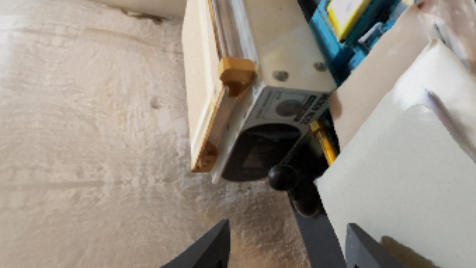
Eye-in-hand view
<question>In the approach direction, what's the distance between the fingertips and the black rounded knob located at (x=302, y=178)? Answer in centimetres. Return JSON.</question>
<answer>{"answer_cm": 12}</answer>
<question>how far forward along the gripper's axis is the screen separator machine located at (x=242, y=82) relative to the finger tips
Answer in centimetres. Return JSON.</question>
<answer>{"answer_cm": 9}</answer>
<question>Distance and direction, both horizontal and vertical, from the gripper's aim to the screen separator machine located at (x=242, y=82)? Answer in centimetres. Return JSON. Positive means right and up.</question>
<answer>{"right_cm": -3, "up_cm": 4}</answer>
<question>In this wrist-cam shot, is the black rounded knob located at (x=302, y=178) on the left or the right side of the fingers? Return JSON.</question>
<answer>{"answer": "right"}</answer>
